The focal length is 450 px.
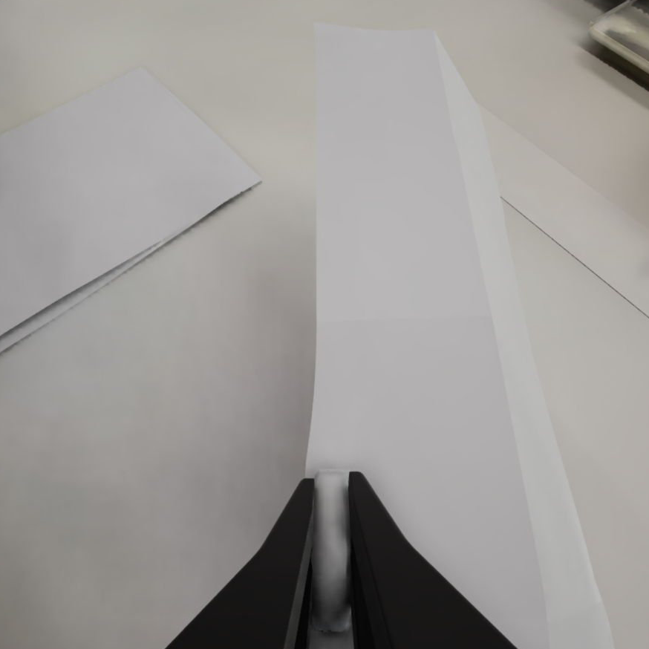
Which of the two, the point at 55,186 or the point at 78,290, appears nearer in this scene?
the point at 78,290

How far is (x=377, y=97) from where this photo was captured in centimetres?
18.3

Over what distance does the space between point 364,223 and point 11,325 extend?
13.23 inches

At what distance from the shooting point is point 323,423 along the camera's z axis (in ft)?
0.401

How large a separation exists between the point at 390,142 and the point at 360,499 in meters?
0.134

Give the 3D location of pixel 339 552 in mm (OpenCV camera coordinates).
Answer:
(3, 49, 96)

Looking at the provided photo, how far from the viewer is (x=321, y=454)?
119 millimetres

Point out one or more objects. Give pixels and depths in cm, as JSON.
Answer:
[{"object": "paper sheet", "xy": [92, 172], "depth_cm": 42.5}]

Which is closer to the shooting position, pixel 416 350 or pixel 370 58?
pixel 416 350

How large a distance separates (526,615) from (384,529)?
4.9cm

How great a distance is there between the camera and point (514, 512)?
0.107 meters

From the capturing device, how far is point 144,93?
0.468 metres

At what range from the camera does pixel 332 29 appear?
7.79 inches

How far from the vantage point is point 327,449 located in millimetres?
119

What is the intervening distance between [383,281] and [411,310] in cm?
1.4

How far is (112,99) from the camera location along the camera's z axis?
1.526 feet

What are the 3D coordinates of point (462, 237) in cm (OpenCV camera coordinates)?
(4.5, -2.8, 14.5)

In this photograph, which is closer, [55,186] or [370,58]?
[370,58]
